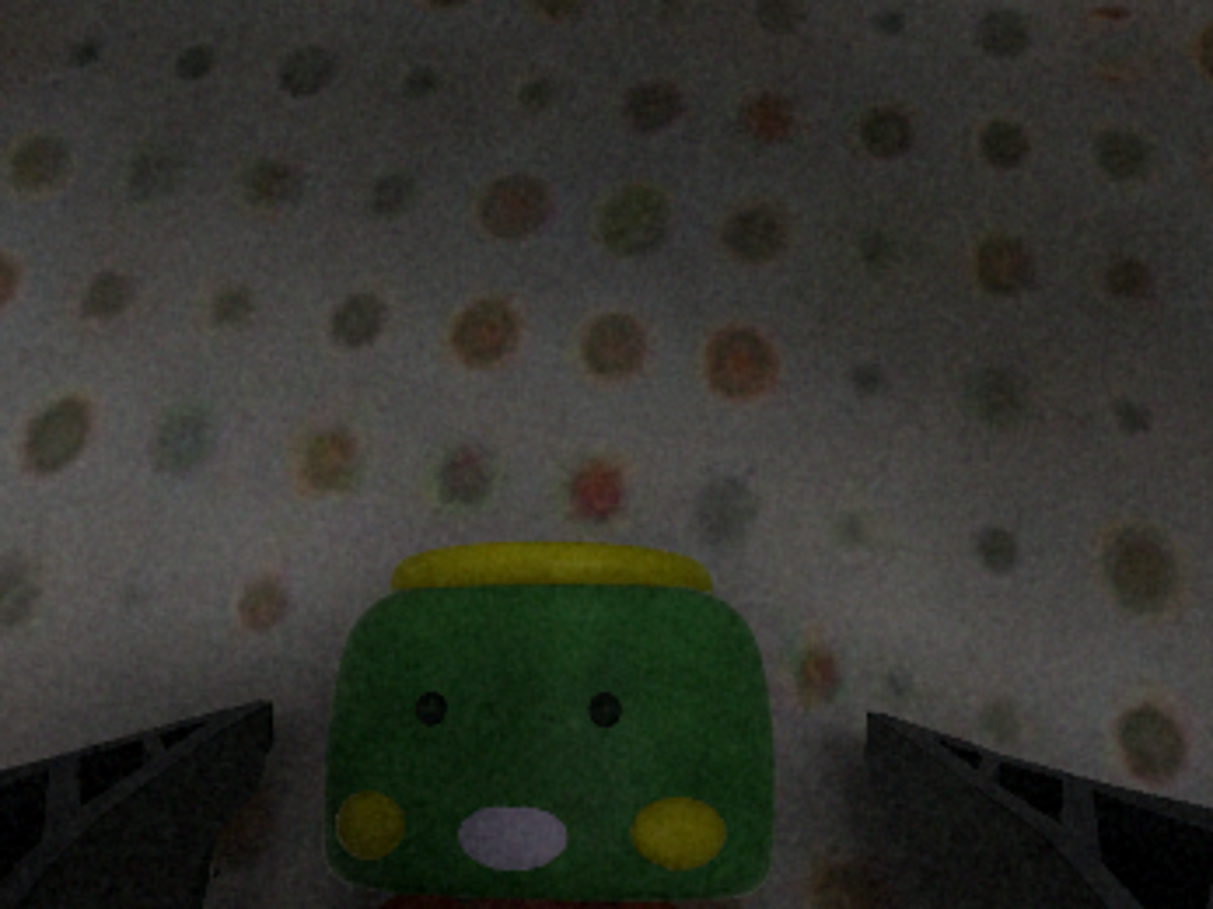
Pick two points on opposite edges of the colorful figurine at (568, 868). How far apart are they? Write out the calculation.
Real size ≈ 3.7 cm
Edges: (329, 868), (771, 868)
Apparent size = 771 - 329 = 442 px
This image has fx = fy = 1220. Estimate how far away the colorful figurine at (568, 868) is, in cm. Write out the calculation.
Depth = focal length × real size / apparent size = 1220 × 3.7 / 442 = 10.2 cm
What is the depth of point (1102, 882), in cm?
7.2
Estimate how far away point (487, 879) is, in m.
0.10
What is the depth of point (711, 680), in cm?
10.2
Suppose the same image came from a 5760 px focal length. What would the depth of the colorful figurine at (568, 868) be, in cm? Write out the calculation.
Depth = focal length × real size / apparent size = 5760 × 3.7 / 442 = 48.2 cm
